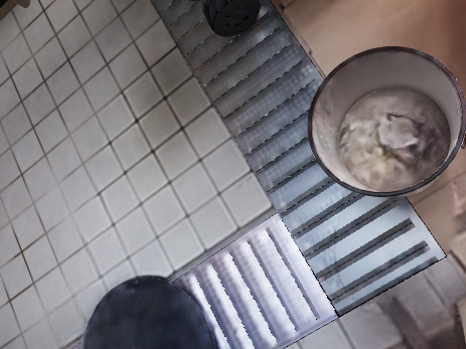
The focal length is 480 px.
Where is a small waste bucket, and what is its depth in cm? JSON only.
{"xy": [325, 135], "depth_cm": 95.1}
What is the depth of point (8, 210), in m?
1.57
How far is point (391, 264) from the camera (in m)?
1.09
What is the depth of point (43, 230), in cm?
149.8
